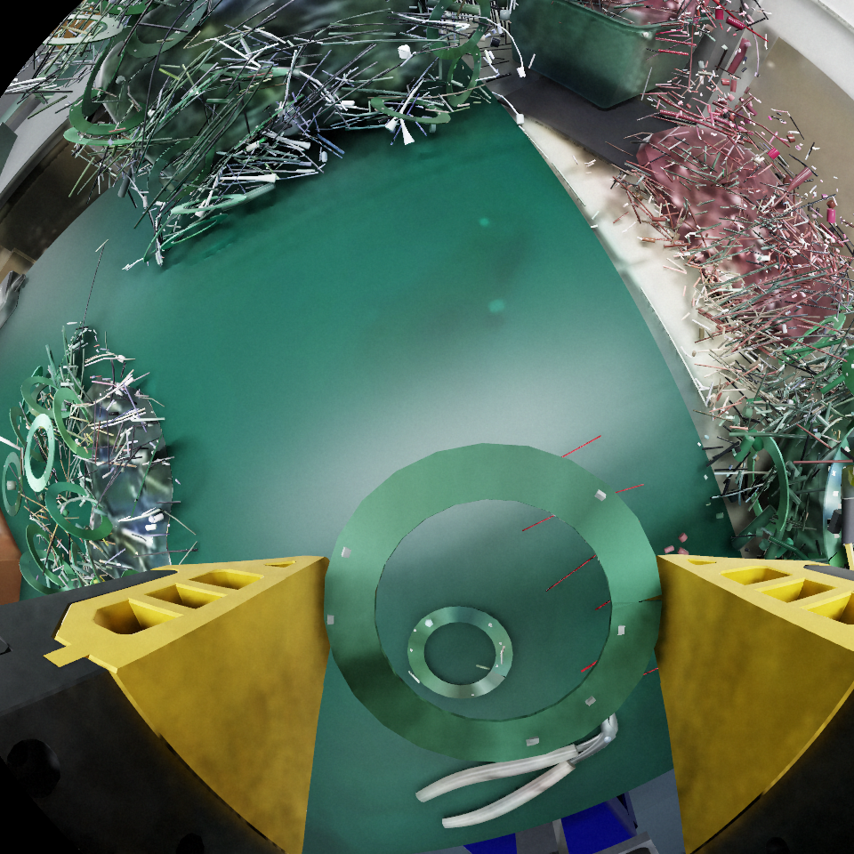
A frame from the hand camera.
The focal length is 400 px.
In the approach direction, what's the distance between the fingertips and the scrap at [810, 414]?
Estimated 130 mm.

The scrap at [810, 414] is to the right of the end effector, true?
Yep

